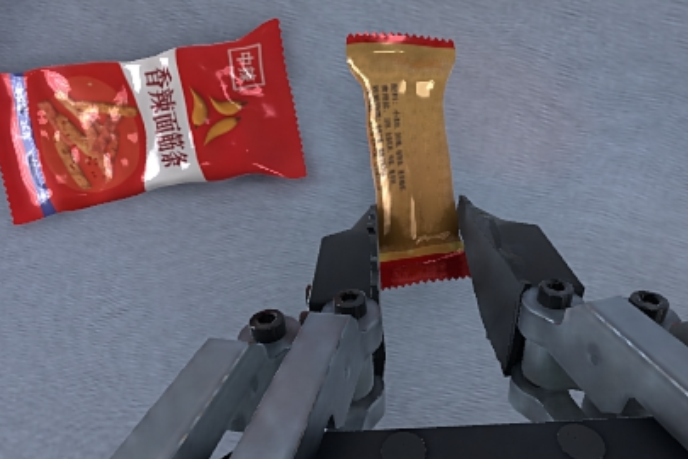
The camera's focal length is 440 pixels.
what's the in-plane offset to the red spicy snack packet at (143, 123) from the tool tip's line
left: 0.108 m and up: 0.012 m
How far forward must the end effector still travel before its fingertips draw level with the red spicy snack packet at (143, 123)?
0.064 m
